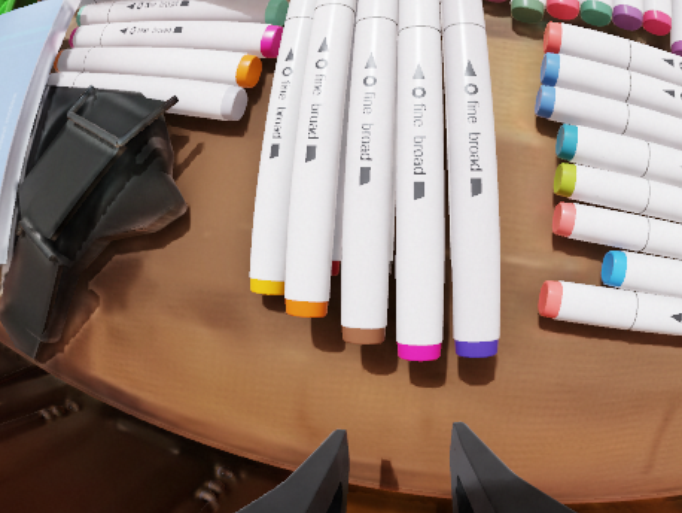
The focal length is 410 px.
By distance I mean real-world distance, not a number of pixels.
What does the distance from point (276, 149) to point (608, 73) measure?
0.134 metres

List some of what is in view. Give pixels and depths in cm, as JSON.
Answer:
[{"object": "pink cap marker", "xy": [417, 181], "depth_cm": 12.5}, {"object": "purple cap marker", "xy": [483, 339], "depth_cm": 12.0}, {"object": "orange cap marker", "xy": [317, 157], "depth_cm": 13.3}]

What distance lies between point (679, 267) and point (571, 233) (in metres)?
0.048

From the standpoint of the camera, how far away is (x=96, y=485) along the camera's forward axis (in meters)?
0.315

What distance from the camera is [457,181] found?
0.407ft

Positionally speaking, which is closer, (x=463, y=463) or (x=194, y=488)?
(x=463, y=463)

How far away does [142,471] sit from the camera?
1.199ft

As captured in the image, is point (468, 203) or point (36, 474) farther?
point (36, 474)

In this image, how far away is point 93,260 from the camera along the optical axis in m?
0.187

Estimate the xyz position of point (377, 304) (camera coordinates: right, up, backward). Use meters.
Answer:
(0.011, -0.015, -0.129)

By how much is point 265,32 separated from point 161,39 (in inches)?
2.35

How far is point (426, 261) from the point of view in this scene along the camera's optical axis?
12.4 cm

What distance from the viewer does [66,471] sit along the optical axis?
31.5 centimetres

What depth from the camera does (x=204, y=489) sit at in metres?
0.371

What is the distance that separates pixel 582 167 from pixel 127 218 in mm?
189

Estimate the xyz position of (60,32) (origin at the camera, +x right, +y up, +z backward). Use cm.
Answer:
(-17.0, 12.3, -17.6)

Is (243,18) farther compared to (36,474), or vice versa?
(36,474)

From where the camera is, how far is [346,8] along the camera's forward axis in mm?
135
